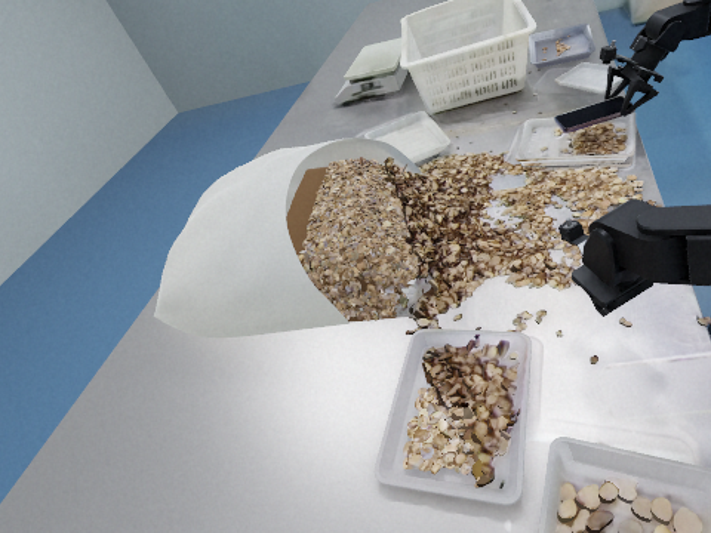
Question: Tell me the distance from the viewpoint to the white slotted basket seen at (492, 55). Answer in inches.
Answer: 50.3

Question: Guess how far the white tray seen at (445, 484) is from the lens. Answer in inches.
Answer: 24.2

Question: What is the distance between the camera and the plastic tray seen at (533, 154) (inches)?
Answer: 43.6

